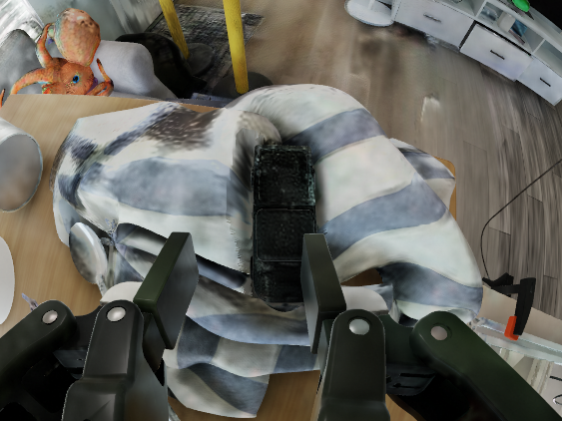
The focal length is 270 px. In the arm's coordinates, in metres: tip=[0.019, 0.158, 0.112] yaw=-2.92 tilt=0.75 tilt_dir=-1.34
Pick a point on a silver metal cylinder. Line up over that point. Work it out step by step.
Silver metal cylinder: pixel (3, 154)
Where the gripper would land: (252, 258)
Offset right in the picture ≈ -0.187 m
Offset up in the picture ≈ 0.060 m
Picture right, in the arm's axes = (cos(yaw), sin(yaw)) = (cos(-2.92), sin(-2.92)) = (-0.976, -0.220)
Picture up, in the arm's axes = (-sin(yaw), cos(yaw)) = (0.220, -0.976)
Move = offset right * picture right + offset up * picture up = -0.187 * (-0.976, -0.220) + 0.060 * (0.220, -0.976) = (0.196, -0.017) m
New position = tip + move = (0.019, 0.158) + (0.196, -0.017) = (0.215, 0.141) m
Length of the move = sqrt(0.196^2 + (-0.017)^2) = 0.197 m
Lined up to begin with (within 0.02 m)? 0.197 >= 0.02, so no
